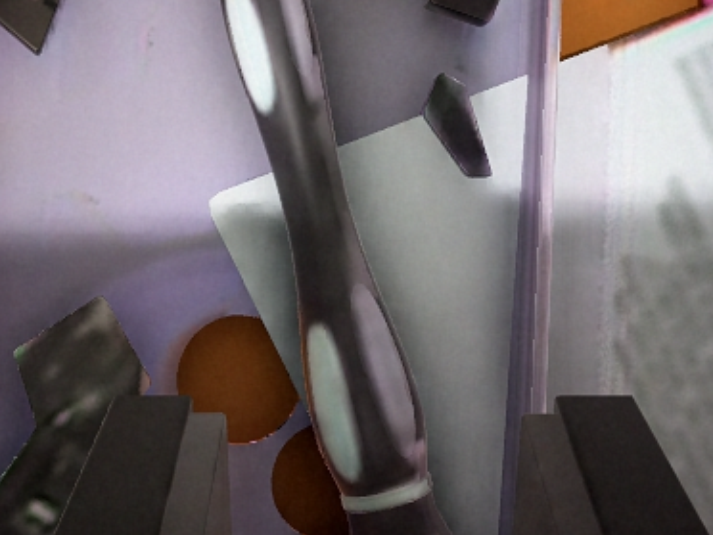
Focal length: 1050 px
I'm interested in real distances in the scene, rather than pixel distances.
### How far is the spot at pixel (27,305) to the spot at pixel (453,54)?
0.074 m

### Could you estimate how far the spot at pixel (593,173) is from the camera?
0.165 m

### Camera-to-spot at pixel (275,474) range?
0.156 m

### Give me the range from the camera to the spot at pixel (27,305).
0.147 m

